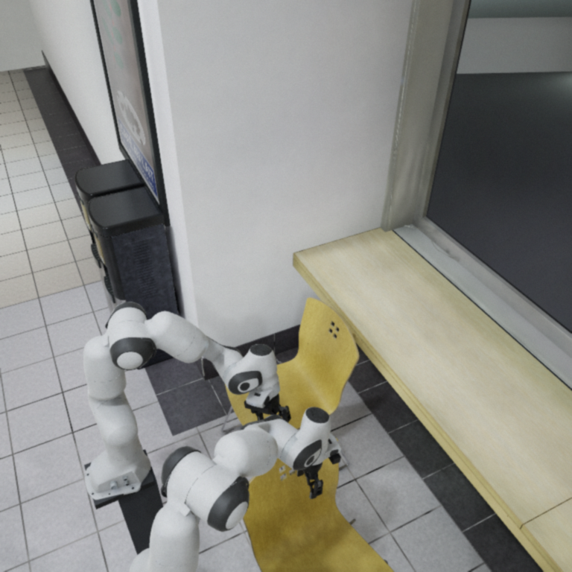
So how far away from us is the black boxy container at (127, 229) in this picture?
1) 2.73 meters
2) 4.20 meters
1) 2.73 meters

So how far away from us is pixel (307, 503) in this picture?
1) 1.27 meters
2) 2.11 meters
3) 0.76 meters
2) 2.11 meters

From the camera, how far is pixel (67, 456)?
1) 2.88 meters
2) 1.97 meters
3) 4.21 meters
1) 2.88 meters

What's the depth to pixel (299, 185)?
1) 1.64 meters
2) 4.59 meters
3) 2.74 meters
3) 2.74 meters

